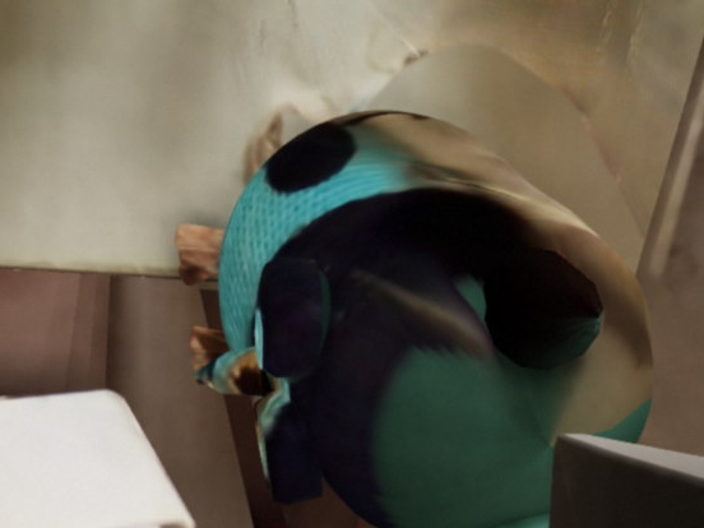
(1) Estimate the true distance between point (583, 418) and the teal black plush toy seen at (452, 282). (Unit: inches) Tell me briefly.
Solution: roughly 1.8 inches
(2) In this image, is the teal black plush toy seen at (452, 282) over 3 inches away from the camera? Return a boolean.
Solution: true
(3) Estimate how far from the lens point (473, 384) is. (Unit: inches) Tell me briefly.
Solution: Depth: 7.2 inches.
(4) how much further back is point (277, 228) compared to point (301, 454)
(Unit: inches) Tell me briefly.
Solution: My estimate is 1.3 inches.
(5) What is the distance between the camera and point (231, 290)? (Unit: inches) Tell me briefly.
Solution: 10.2 inches.
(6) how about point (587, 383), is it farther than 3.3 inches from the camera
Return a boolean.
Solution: true
